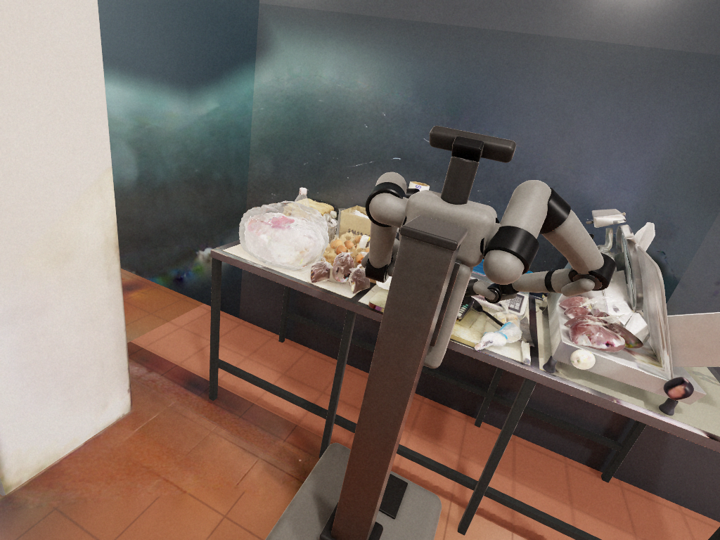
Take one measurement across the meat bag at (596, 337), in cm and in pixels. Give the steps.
Actual size ≈ 8.1 cm
Edges: (594, 348), (600, 322)
Apparent size = √((600 − 594)² + (348 − 322)²) = 27 px
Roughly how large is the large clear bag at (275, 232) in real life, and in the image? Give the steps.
Actual size ≈ 36.0 cm
Edges: (239, 225), (328, 243)
Apparent size = √((328 − 239)² + (243 − 225)²) = 91 px
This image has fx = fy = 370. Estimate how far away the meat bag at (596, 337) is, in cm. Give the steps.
Depth = focal length × actual size ÷ apparent size = 370 × 8.1 ÷ 27 = 111.0 cm
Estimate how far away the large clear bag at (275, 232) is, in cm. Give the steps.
Depth = focal length × actual size ÷ apparent size = 370 × 36.0 ÷ 91 = 146.4 cm
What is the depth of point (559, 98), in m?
1.432
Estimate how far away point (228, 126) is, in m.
2.046
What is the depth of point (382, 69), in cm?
164.8
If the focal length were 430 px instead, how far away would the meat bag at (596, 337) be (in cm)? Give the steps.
Depth = focal length × actual size ÷ apparent size = 430 × 8.1 ÷ 27 = 129.0 cm
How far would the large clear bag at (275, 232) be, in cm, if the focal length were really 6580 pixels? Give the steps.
Depth = focal length × actual size ÷ apparent size = 6580 × 36.0 ÷ 91 = 2603.1 cm
